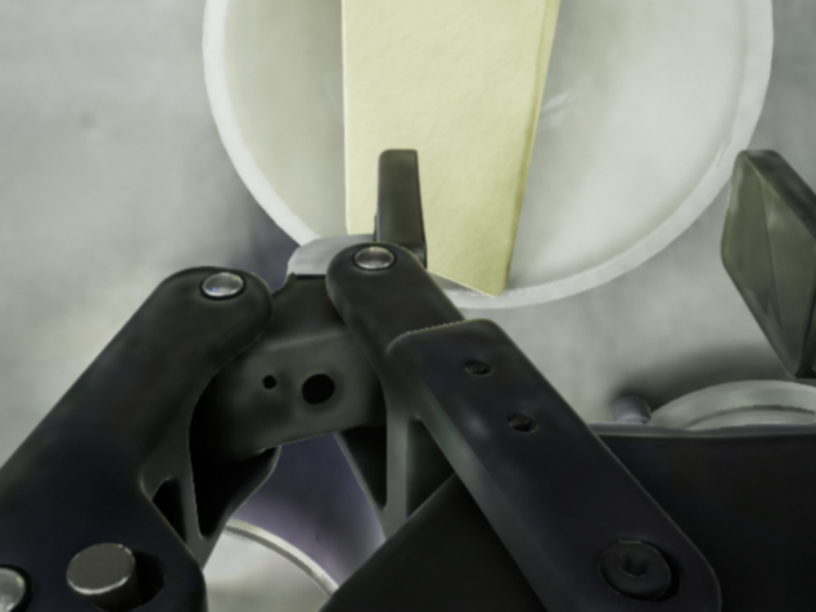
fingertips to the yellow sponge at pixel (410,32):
52 mm
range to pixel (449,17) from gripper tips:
51 mm
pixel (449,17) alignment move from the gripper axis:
19 mm left and 18 mm up
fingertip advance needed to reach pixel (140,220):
102 mm
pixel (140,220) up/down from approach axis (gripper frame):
58 mm down
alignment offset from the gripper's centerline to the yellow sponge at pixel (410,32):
27 mm left and 16 mm up
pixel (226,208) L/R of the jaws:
left
